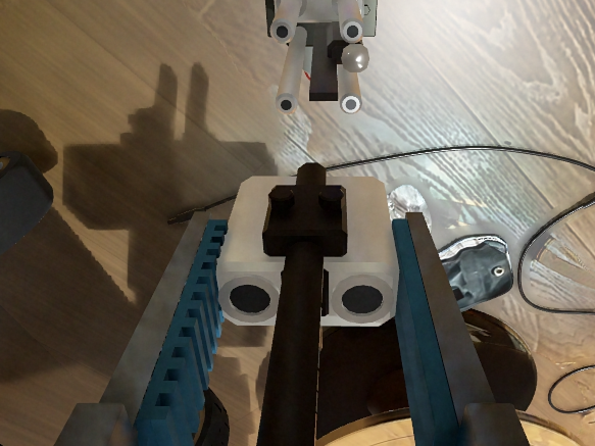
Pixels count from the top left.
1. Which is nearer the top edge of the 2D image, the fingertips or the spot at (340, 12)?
the spot at (340, 12)
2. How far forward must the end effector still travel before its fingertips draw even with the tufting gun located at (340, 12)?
approximately 8.8 cm
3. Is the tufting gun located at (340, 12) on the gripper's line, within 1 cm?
no
